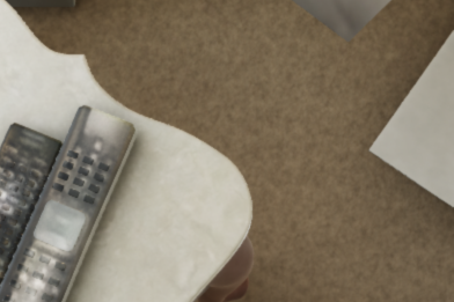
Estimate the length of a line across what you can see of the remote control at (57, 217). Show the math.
Physical size ≈ 4.9 cm
Endpoints: (34, 207), (93, 233)
Apparent size = √((93 − 34)² + (233 − 207)²) = 64 px
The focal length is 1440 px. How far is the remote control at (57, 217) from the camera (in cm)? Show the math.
Distance = focal length × physical size / apparent size = 1440 × 4.9 / 64 = 110.3 cm
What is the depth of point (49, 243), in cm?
108.3
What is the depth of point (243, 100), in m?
1.71
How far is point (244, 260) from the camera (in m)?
1.35
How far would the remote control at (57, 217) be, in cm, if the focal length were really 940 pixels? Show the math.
Distance = focal length × physical size / apparent size = 940 × 4.9 / 64 = 72.0 cm
